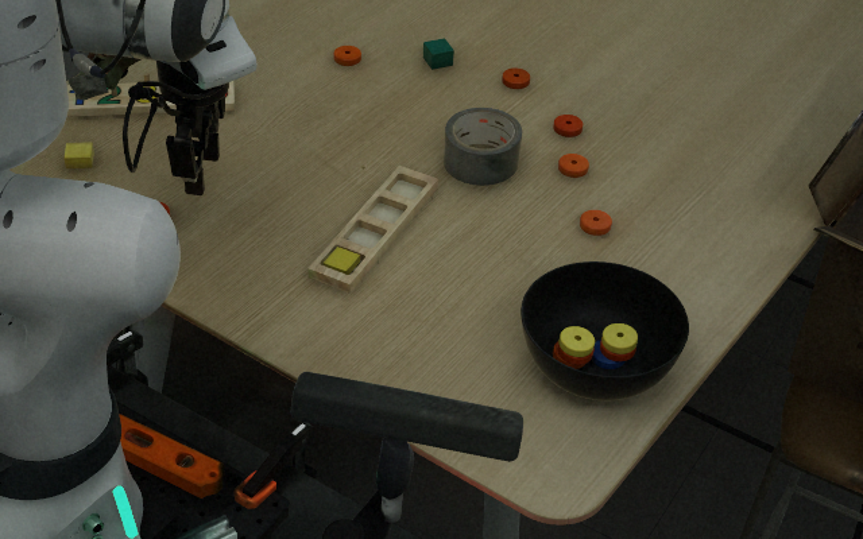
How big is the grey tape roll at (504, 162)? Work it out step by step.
Physical span ≈ 9.1 cm
Edge pixels: (443, 146), (520, 146)
Span in pixels = 520 - 443 = 77 px
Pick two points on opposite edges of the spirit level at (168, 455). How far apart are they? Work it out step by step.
Physical span ≈ 4.0 cm
Edge pixels: (158, 476), (176, 440)
Span in pixels = √((176 - 158)² + (476 - 440)²) = 40 px
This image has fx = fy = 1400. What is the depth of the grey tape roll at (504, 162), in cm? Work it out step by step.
Distance = focal length × physical span / span in pixels = 1400 × 9.1 / 77 = 165.5 cm
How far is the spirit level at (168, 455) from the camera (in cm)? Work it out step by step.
Distance = focal length × physical span / span in pixels = 1400 × 4.0 / 40 = 140.0 cm
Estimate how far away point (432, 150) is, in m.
1.734
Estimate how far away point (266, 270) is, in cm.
155.6
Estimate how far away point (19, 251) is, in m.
1.032
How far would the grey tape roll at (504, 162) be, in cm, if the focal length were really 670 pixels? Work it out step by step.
Distance = focal length × physical span / span in pixels = 670 × 9.1 / 77 = 79.2 cm
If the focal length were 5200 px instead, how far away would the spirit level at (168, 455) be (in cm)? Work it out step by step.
Distance = focal length × physical span / span in pixels = 5200 × 4.0 / 40 = 520.0 cm
